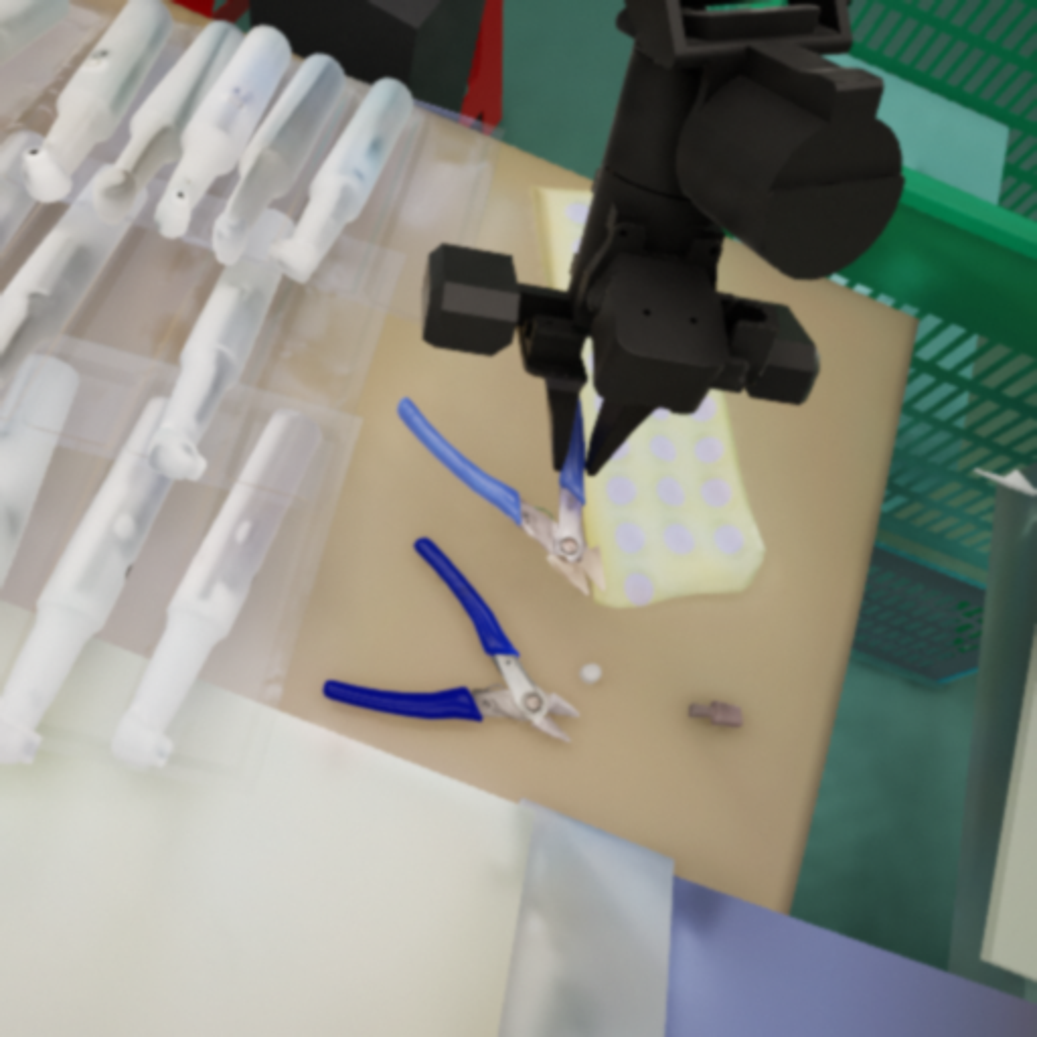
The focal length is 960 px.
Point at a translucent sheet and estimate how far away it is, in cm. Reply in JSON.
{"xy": [606, 922], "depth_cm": 48.6}
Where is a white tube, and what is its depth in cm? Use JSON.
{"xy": [183, 636], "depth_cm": 45.8}
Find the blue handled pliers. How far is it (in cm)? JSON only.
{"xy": [570, 557], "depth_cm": 48.5}
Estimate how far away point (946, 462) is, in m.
0.940
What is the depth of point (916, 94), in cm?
113.3
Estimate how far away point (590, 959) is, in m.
0.478
